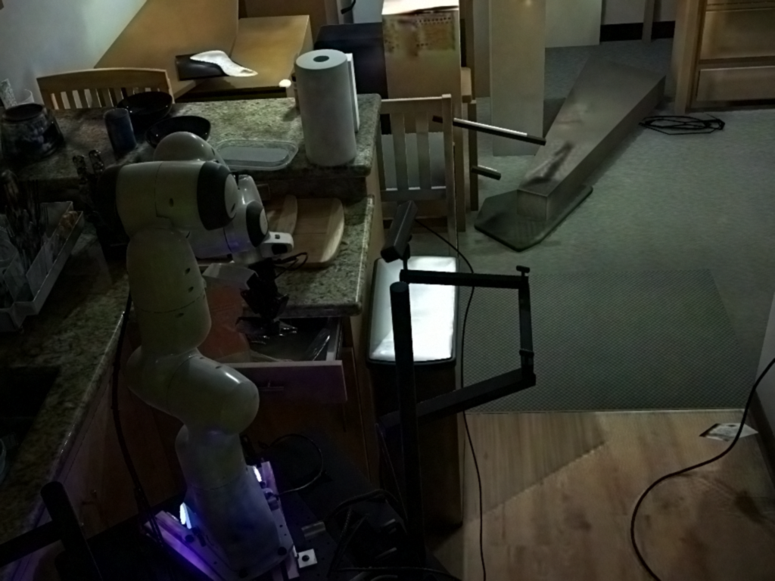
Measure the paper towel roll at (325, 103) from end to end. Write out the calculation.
Actual size ≈ 30.5 cm
Endpoints: (318, 50), (334, 165)
Size in pixels = √((334 − 318)² + (165 − 50)²) = 116 px
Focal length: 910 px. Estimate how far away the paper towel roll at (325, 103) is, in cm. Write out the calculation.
Distance = focal length × actual size / size in pixels = 910 × 30.5 / 116 = 239.3 cm
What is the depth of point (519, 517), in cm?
266.4
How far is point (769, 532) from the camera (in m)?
2.56
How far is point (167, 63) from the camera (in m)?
3.55
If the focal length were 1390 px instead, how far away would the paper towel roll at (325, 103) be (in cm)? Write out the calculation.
Distance = focal length × actual size / size in pixels = 1390 × 30.5 / 116 = 365.5 cm
